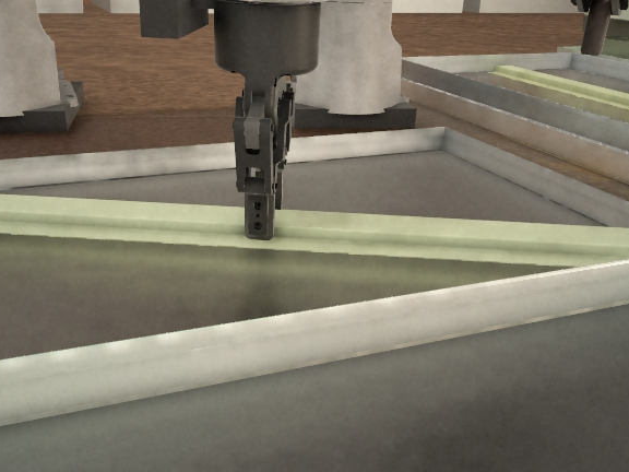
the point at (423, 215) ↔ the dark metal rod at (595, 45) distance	8.3 in
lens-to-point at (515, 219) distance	24.0 in
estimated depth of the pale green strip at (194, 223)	20.3 in
